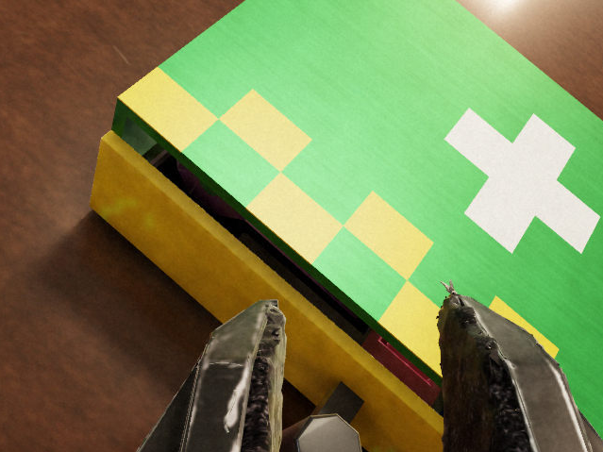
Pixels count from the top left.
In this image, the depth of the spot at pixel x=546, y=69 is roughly 0.308 meters.
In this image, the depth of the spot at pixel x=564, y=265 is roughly 0.184 meters.
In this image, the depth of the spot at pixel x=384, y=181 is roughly 0.176 meters.
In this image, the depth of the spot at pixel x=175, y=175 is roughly 0.210 meters.
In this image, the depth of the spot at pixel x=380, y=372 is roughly 0.168 meters.
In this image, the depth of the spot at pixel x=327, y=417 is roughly 0.156 meters.
